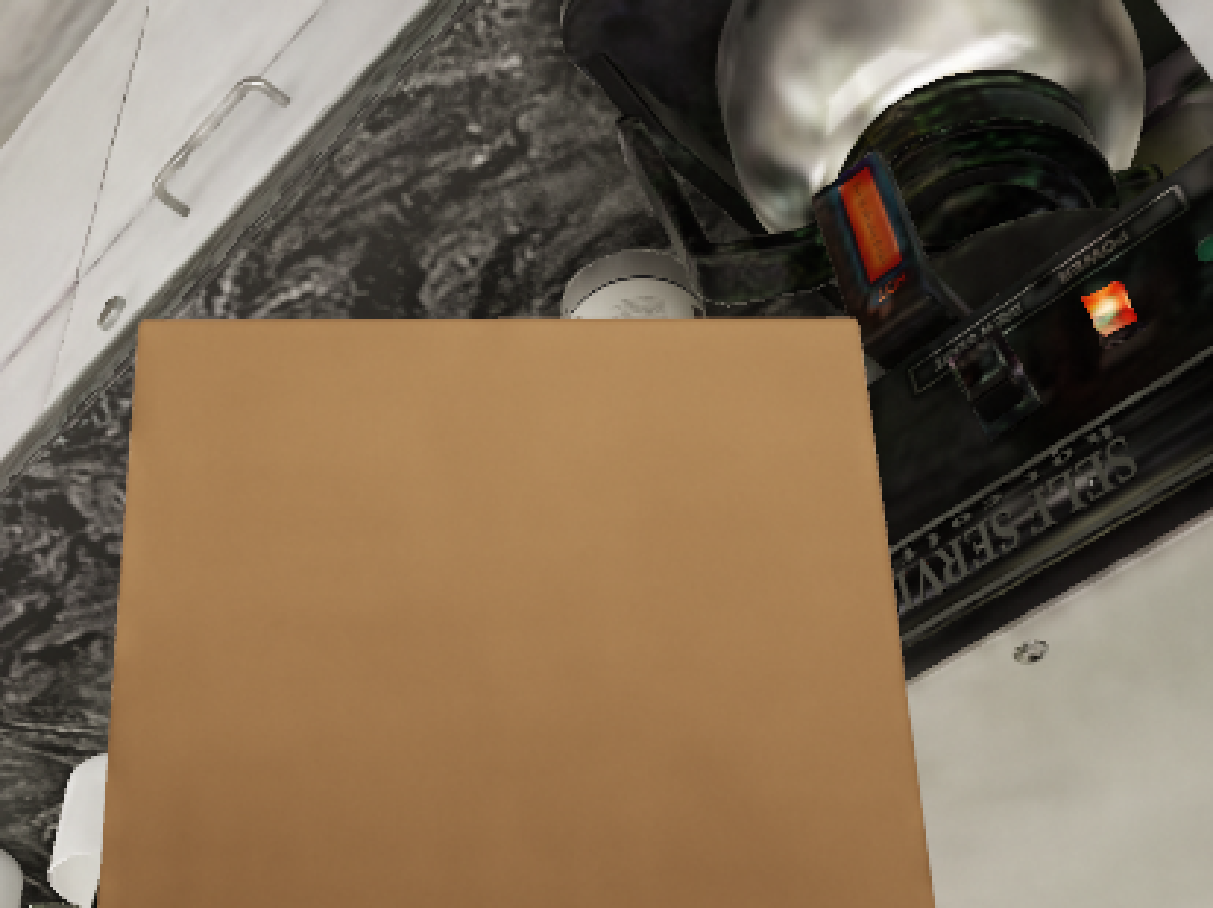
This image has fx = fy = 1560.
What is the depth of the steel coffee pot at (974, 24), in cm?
62.3
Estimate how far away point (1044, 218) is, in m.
0.512
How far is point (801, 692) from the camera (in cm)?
14.8
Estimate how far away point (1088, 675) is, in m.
0.386
